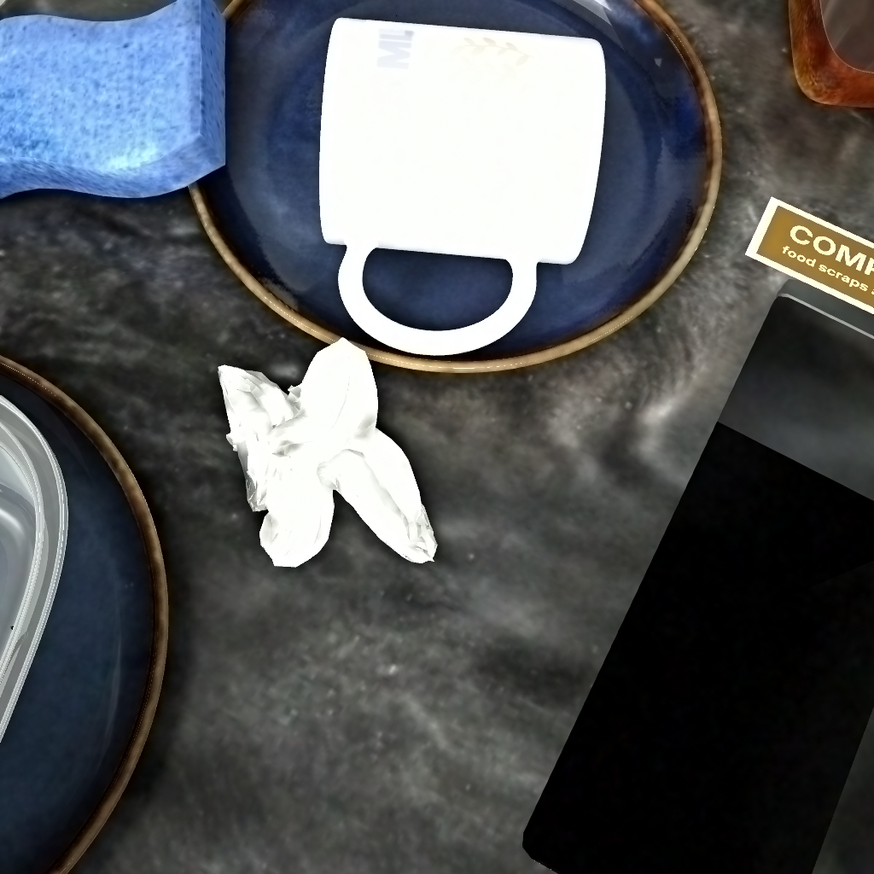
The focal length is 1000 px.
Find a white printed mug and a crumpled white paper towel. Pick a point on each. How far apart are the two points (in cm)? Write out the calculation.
White printed mug: pixel (527, 117), depth ≈ 33.3 cm
Crumpled white paper towel: pixel (369, 467), depth ≈ 36.3 cm
Offset in the image plane ≈ 13.0 cm
Depth offset = 36.3 - 33.3 = 3.0 cm
Distance = sqrt(offset in the image plane^2 + depth offset^2) = sqrt(13.0^2 + 3.0^2) = 13.3 cm
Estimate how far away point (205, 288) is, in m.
0.401
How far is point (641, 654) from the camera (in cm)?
109.4
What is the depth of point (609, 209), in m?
0.415
